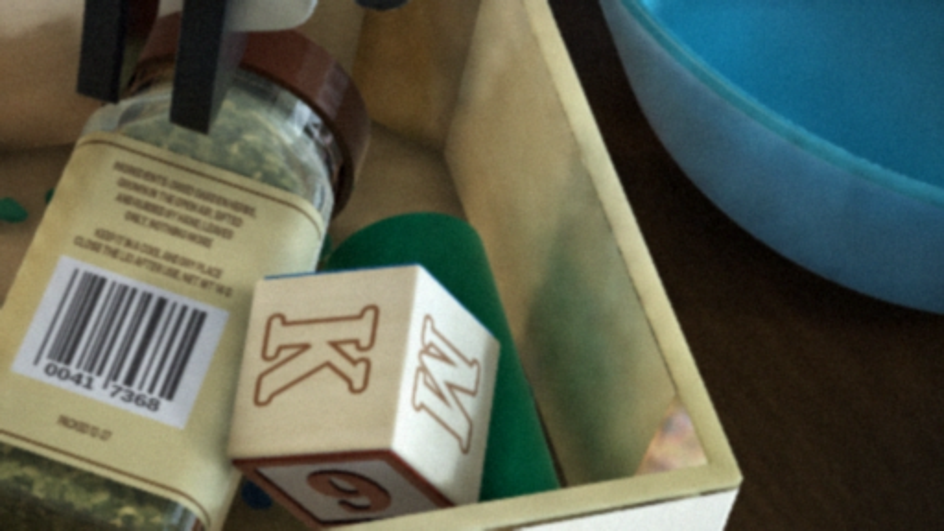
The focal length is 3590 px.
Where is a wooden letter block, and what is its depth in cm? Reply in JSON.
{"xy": [386, 342], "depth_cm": 54.5}
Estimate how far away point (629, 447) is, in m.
0.578
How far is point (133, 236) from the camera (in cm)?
56.9
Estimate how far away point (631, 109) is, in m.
0.671
